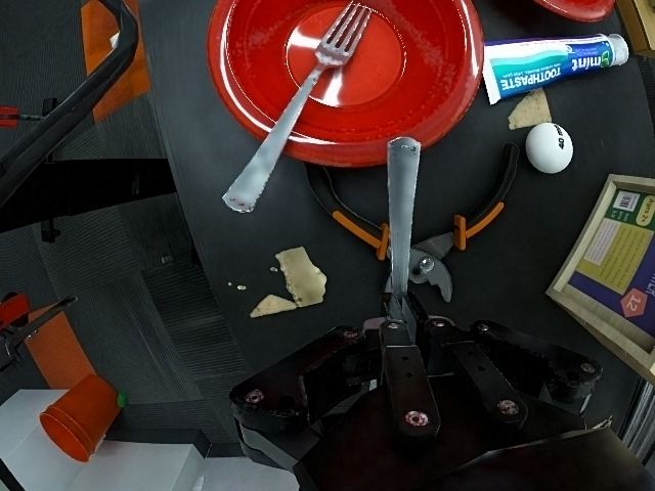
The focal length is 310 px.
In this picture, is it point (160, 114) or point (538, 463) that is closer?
point (538, 463)

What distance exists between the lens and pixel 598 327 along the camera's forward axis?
0.167m

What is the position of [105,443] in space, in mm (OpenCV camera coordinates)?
(-1200, 1072, 1159)

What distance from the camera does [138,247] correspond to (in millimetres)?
1021

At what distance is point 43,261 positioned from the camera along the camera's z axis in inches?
41.74

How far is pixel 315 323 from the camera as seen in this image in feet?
0.831

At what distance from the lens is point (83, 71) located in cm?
85.6

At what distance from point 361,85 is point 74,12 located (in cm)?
156.9

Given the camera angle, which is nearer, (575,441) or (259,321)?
(575,441)

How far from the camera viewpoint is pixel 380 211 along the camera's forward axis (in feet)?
0.757

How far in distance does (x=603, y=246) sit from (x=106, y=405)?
1771 mm

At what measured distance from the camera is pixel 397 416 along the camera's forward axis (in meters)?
0.067

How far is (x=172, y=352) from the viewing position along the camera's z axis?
3.692 feet

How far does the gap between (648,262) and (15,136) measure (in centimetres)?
199.3

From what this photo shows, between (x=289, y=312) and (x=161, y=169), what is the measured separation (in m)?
0.516

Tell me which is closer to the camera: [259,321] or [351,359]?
[351,359]

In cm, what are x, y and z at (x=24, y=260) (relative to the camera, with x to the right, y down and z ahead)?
(-154.7, 7.6, 106.7)
